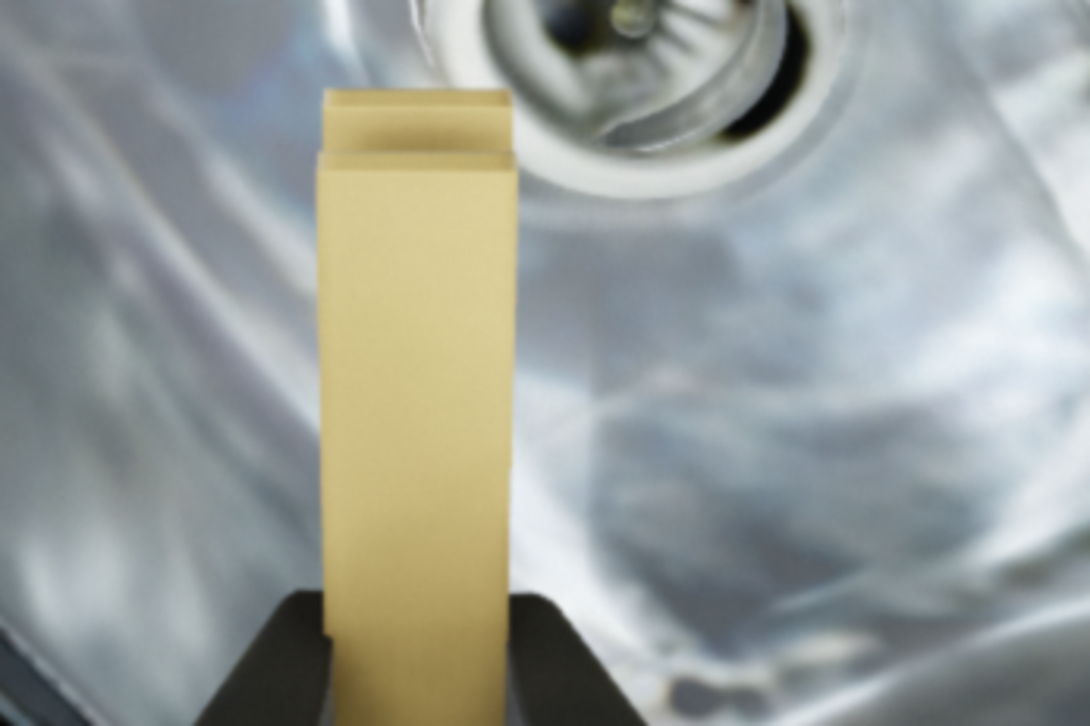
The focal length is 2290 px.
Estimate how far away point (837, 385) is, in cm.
66.7
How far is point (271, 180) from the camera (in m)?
0.650
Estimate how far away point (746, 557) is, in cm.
70.8
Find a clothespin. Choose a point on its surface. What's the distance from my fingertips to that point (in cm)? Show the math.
Where the fingertips would meet: pixel (418, 671), depth ≈ 14.3 cm
Clothespin: pixel (391, 249), depth ≈ 11.9 cm
Forward = object depth − fingertip depth = 11.9 − 14.3 = -2.4 cm
Right of the fingertips ≈ -0.2 cm
Down from the fingertips ≈ -2.7 cm
Straight-line distance = √(forward² + right² + down²) = √((-2.4)² + (-0.2)² + (-2.7)²) = 3.6 cm
